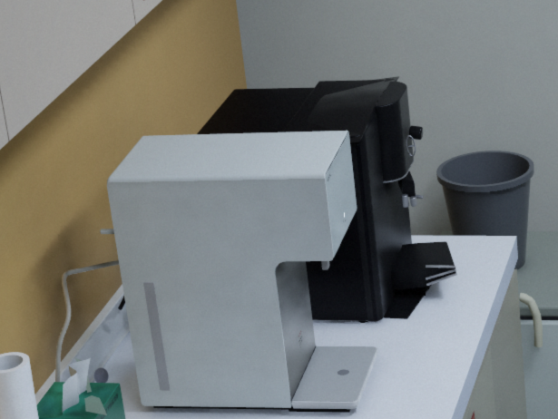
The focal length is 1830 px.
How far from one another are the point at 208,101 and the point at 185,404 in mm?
922

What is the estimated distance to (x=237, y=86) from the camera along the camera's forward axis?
3722mm

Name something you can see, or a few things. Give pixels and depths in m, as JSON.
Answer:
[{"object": "light grey water dispenser", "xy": [192, 255], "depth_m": 2.669}]

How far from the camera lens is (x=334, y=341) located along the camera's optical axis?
295.3 centimetres

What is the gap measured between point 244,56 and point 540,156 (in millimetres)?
638

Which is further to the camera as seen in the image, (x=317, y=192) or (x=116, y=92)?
(x=116, y=92)

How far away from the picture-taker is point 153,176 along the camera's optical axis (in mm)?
2639

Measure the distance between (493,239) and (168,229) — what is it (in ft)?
2.641

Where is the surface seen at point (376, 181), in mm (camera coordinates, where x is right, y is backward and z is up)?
(159, -2960, 45)

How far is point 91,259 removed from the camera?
2.972m

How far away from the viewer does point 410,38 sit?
364.8cm

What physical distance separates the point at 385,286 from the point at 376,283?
0.046 meters

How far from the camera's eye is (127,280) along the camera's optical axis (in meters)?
2.711

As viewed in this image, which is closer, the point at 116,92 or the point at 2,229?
the point at 2,229

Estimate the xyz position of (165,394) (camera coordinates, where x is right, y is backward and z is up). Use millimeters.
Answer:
(-172, -2775, -281)

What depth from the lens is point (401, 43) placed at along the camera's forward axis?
3657mm

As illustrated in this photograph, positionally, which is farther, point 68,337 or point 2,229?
point 68,337

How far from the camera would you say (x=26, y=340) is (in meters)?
2.730
